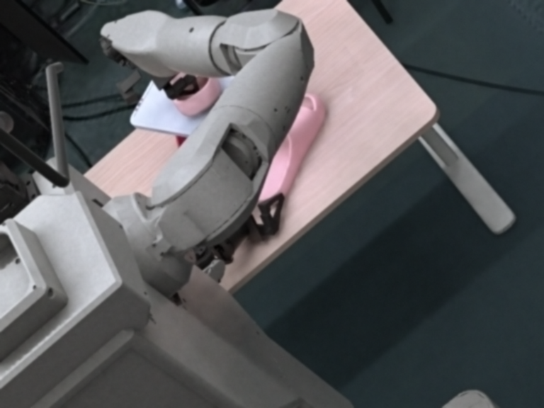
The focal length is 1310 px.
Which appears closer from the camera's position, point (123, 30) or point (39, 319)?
point (39, 319)

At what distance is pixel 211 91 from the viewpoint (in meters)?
2.575

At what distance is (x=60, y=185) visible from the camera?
146.8cm

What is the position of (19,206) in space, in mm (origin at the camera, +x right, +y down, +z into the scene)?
(-341, 3, 1768)

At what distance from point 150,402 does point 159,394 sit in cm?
1.5

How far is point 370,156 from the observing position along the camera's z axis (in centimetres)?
252.8

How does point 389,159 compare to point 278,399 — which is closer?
point 278,399

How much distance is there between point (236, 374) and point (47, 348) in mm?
347

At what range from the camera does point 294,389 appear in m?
1.998

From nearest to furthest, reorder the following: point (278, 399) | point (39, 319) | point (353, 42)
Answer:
point (39, 319) → point (278, 399) → point (353, 42)

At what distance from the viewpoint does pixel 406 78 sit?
2584 millimetres

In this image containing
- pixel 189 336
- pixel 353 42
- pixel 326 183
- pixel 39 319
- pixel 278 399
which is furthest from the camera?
pixel 353 42

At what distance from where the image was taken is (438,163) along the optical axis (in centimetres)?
320.8

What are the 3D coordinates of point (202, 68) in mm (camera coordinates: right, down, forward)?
(-118, -229, 2213)

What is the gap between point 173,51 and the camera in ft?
7.384

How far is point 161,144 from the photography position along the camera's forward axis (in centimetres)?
291.9

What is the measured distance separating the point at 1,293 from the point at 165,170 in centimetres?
31.8

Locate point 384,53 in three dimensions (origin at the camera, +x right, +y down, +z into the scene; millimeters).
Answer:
(229, -305, 2657)

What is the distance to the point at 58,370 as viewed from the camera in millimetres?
1551

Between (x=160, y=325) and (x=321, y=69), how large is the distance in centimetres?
120.0

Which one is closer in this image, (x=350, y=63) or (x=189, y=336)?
(x=189, y=336)

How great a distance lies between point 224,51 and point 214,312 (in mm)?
472

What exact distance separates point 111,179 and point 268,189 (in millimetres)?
498
